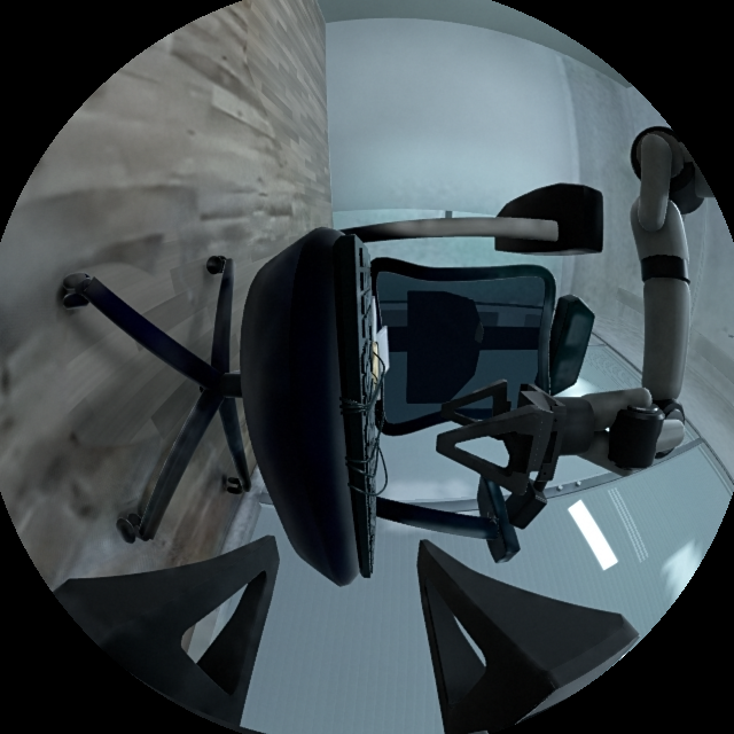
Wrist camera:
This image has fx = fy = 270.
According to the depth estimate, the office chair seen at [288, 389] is 6.1 inches from the camera.
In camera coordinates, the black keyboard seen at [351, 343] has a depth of 7.5 inches.
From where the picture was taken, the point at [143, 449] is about 15.6 inches away.
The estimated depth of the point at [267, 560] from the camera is 2.8 inches.
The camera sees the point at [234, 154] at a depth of 24.4 inches.
